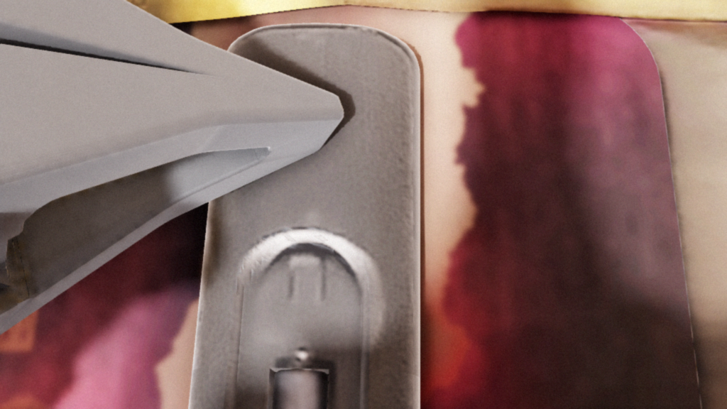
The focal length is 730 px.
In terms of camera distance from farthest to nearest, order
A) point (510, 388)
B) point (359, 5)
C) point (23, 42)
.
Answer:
point (359, 5) → point (510, 388) → point (23, 42)

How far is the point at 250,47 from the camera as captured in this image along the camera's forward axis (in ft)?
0.51

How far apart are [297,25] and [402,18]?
37mm

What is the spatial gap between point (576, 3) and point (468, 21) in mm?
26

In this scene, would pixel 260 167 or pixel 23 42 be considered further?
pixel 260 167

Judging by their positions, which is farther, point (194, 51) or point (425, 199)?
point (425, 199)

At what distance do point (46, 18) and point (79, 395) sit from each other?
0.299 feet

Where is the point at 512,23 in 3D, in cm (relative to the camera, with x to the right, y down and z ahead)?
(3.7, -4.5, 18.1)

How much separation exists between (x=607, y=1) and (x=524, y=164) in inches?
1.87

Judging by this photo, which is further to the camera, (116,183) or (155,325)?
(155,325)

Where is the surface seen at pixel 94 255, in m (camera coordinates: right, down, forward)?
(-0.046, 0.009, 0.126)

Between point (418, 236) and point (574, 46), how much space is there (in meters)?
0.07

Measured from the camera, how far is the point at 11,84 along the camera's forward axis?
0.09 meters

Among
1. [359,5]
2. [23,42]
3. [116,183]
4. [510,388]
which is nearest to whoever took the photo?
[23,42]

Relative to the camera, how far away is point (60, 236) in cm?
12.6

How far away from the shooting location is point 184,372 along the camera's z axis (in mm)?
156

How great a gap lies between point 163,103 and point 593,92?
4.36 inches

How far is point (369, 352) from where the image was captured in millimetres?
133

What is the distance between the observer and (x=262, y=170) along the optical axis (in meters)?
0.14

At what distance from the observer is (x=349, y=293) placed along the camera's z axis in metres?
0.14

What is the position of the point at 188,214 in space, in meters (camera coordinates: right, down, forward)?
(-0.040, 0.002, 0.167)

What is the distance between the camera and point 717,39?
0.18 m

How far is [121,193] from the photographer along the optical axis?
0.13 meters
